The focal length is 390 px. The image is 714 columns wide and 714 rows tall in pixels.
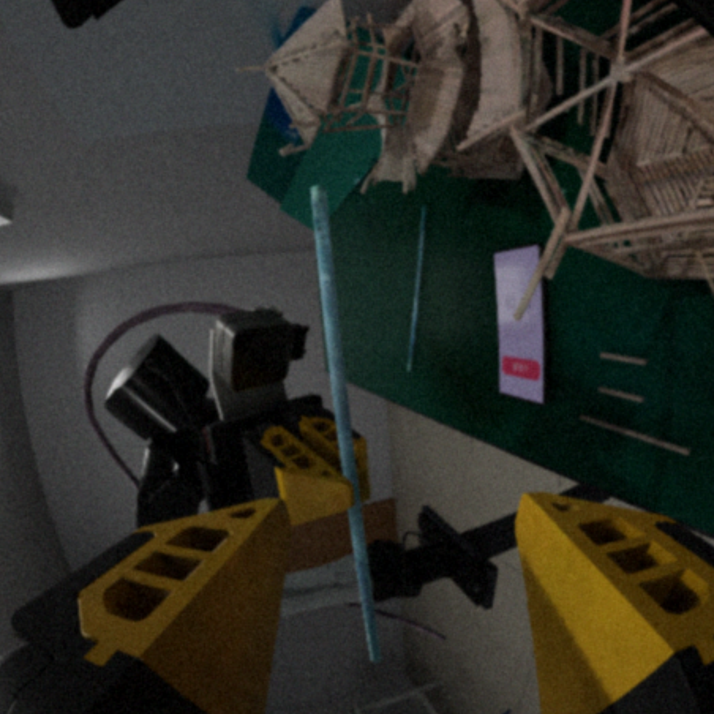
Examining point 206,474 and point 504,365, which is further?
point 504,365

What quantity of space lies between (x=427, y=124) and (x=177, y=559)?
0.350 metres

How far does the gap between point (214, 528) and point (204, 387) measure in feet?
0.771

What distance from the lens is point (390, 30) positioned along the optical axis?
311mm

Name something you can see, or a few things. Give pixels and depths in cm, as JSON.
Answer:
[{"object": "wooden stick model", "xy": [504, 67], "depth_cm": 19.2}, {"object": "glue stick", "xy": [323, 256], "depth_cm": 17.7}]

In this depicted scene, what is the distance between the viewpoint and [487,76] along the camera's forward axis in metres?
0.218

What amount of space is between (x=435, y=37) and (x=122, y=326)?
0.353 m

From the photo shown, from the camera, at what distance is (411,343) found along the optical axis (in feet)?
2.066

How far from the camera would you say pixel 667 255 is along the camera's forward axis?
207mm

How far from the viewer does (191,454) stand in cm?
31.9

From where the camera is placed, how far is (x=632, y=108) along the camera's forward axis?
0.199 meters

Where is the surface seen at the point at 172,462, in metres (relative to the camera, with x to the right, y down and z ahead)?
(-0.153, 0.086, 0.287)

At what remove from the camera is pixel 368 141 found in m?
0.627

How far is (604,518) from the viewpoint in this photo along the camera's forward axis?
0.063 meters

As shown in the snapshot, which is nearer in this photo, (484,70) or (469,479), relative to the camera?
(484,70)

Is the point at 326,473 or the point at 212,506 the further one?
the point at 212,506

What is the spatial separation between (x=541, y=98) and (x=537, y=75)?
0.138 meters

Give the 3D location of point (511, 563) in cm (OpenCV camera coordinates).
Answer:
(71.7, 95.7, 151.6)
